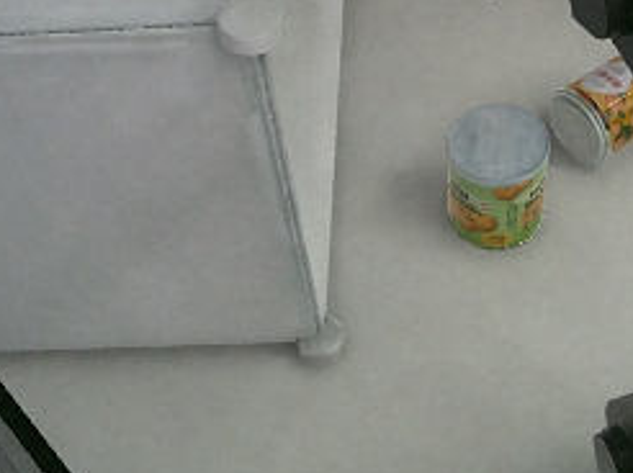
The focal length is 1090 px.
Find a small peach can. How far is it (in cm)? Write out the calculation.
Position in the image: (513, 206)
Edges: (448, 206), (542, 206)
Size in pixels = 542 − 448 = 94 px
Actual size ≈ 7.1 cm
Depth = focal length × actual size / size in pixels = 1090 × 7.1 / 94 = 82.3 cm
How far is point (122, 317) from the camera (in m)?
0.769
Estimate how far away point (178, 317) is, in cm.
77.0
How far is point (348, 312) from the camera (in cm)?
81.9
